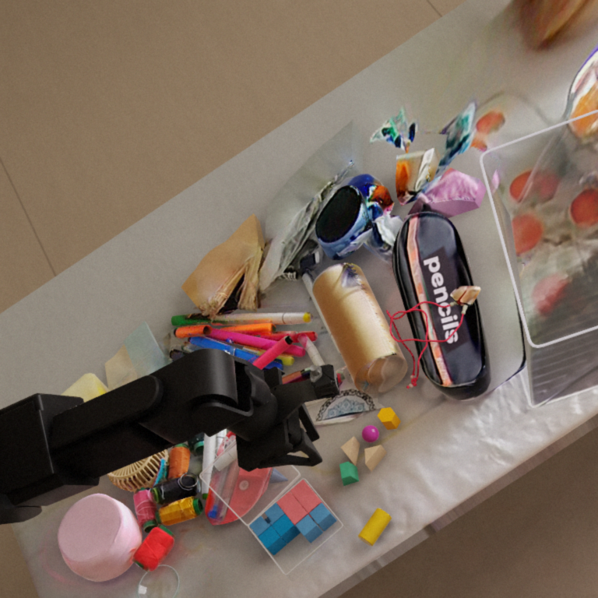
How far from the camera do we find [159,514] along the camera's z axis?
1900mm

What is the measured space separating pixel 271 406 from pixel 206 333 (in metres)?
0.32

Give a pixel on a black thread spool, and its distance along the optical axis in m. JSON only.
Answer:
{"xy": [174, 488], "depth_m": 1.902}

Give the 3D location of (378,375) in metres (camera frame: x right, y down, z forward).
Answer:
(0.092, 0.089, 1.894)

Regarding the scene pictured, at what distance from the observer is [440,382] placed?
5.951 feet

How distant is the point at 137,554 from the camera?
1.88 metres

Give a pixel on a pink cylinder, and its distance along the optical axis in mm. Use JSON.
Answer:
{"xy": [92, 545], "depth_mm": 1876}

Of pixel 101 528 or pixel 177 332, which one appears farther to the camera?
pixel 177 332

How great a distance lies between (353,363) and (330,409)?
0.257 ft

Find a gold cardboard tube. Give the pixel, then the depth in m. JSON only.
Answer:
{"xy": [377, 357], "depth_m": 1.847}

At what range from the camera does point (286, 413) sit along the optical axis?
1.71m

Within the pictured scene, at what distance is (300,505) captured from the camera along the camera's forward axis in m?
1.83

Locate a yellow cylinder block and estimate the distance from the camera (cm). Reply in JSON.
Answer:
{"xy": [375, 522], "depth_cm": 178.5}

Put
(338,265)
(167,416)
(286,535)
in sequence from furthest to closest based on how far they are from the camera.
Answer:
(338,265) > (286,535) > (167,416)

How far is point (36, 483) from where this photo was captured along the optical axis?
1.75 meters

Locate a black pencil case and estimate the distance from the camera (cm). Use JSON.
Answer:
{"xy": [437, 242], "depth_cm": 191.4}

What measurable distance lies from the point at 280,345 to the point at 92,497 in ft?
0.94

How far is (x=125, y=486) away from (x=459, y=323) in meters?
0.44

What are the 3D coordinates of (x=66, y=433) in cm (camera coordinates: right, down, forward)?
(-24.7, 14.3, 172.5)

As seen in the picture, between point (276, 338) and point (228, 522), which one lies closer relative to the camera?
point (228, 522)

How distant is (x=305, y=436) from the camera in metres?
1.73

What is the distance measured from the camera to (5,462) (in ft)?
5.79
